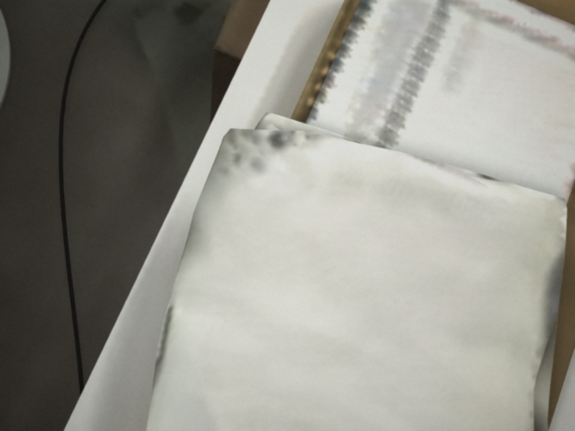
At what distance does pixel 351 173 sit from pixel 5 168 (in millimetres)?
1004

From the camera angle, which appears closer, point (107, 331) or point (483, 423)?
point (483, 423)

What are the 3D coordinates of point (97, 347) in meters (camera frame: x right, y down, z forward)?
(-0.297, 0.206, 1.182)

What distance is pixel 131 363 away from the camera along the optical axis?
0.445m

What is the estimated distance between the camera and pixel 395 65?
0.419m

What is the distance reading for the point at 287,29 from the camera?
20.13 inches

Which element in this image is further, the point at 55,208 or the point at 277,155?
the point at 55,208

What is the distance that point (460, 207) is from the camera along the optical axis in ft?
1.246

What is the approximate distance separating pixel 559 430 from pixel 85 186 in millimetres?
961

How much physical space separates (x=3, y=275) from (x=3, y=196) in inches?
5.19

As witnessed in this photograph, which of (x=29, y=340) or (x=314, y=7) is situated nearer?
(x=314, y=7)

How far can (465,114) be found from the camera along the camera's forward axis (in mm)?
413

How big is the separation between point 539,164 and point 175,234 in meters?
0.218

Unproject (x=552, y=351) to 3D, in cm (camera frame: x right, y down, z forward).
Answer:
(13.2, 6.8, 37.6)

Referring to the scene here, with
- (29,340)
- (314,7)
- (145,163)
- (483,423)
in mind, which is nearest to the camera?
(483,423)

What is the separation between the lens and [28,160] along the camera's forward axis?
125.9 cm

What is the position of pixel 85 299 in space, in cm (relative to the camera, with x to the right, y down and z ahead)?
(-32.2, 13.4, 120.1)

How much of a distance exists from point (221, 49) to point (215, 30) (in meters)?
0.556

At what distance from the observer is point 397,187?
1.251 ft

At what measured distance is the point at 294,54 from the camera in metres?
0.506

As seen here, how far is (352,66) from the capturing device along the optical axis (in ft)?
1.370

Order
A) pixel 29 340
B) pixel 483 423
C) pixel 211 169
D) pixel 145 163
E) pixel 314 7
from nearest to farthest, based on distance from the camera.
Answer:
1. pixel 483 423
2. pixel 211 169
3. pixel 314 7
4. pixel 29 340
5. pixel 145 163

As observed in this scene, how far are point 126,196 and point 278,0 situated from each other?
78.8cm
